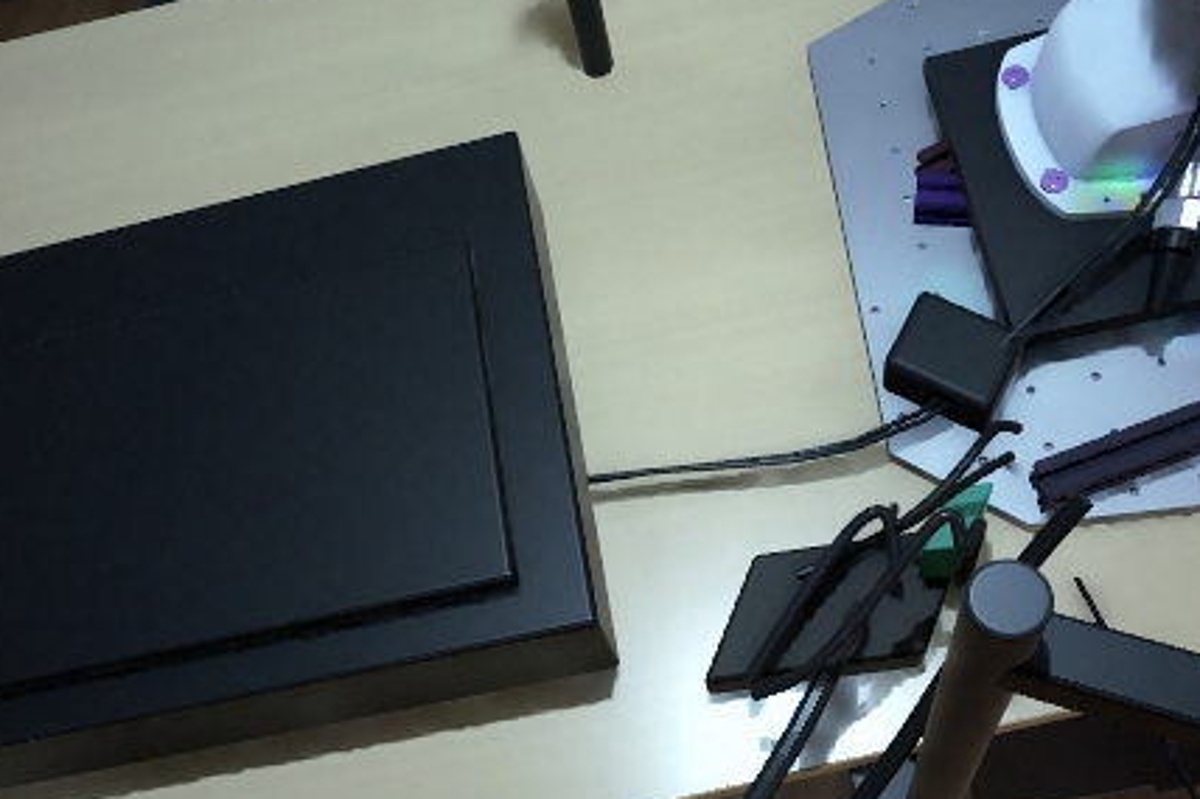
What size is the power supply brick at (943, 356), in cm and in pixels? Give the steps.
Physical span ~ 7.3 cm
Edge pixels: (897, 335), (1007, 386)
Span in the image = sqrt((1007 - 897)**2 + (386 - 335)**2) = 121 px
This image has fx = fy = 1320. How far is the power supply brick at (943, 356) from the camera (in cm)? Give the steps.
Distance = focal length * physical span / span in the image = 1320 * 7.3 / 121 = 79.6 cm
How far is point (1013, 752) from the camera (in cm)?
146.6
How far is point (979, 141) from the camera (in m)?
0.860
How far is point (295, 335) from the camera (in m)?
0.830
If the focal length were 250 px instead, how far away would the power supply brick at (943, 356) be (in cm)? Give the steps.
Distance = focal length * physical span / span in the image = 250 * 7.3 / 121 = 15.1 cm
